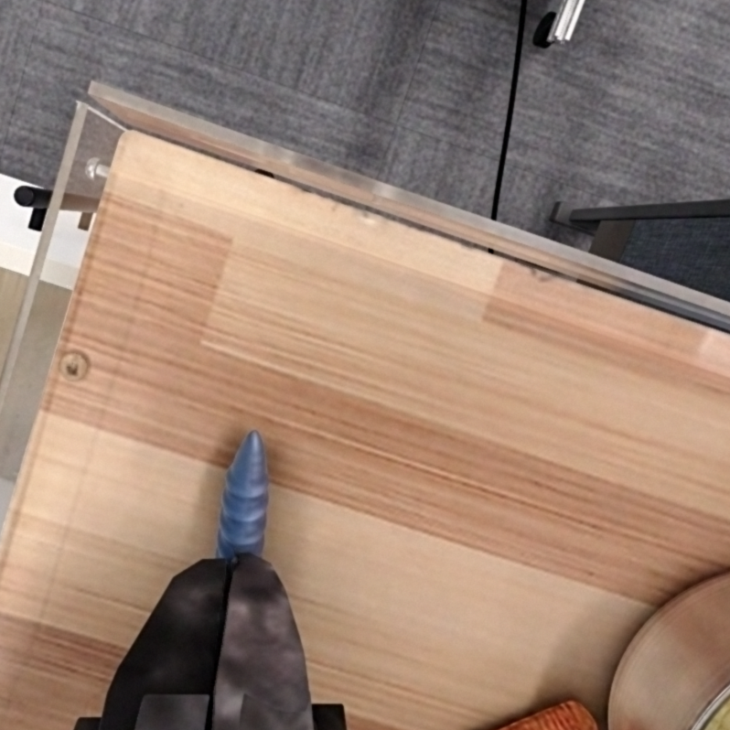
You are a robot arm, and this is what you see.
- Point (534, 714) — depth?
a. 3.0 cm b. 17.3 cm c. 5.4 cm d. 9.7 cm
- b
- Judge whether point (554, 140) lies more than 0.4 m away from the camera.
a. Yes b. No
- a
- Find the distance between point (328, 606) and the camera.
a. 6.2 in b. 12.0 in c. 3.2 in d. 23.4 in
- a
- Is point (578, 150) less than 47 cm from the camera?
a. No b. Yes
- a
